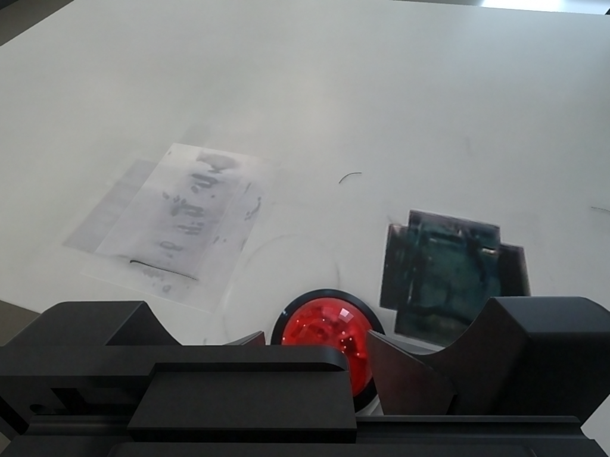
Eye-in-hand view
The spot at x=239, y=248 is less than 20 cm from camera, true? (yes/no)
no

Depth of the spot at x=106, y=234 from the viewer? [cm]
33.2

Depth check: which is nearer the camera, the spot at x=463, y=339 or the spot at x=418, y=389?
spot at x=463, y=339

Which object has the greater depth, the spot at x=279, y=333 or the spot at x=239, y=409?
spot at x=279, y=333

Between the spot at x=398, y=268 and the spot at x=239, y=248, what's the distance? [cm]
18.6

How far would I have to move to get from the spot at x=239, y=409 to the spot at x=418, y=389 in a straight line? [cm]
7.2

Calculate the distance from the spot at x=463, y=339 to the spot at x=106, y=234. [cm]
39.6

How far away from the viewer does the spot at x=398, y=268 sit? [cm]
29.5

